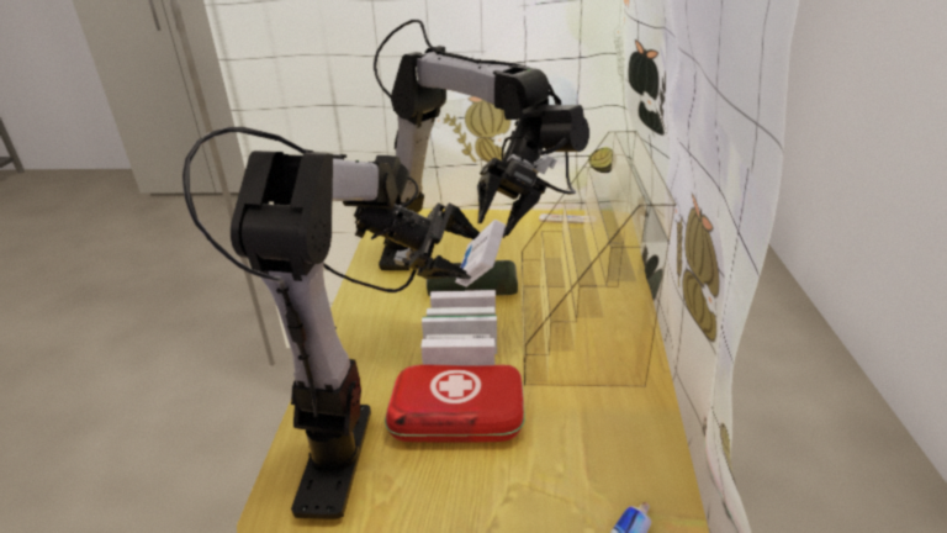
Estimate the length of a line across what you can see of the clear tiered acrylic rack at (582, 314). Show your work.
Physical span ~ 45.8 cm
Opposite edges: (572, 386), (615, 130)
Apparent span = sqrt((615 - 572)**2 + (386 - 130)**2) = 260 px
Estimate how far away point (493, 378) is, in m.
0.948
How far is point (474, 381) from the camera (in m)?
0.943
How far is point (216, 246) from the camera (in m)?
0.566
